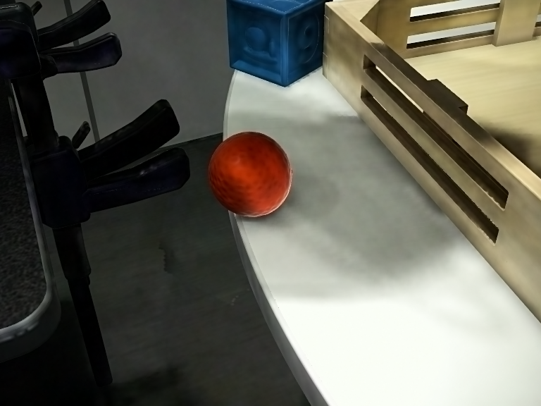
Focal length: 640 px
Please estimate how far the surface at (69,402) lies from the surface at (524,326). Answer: 100.0 cm.
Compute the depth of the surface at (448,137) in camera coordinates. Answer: 33.1 cm.
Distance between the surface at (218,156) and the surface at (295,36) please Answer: 16.0 cm.
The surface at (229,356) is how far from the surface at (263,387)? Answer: 9.5 cm.
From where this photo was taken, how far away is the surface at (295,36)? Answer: 43.5 cm.
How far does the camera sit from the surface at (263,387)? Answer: 112.9 cm.
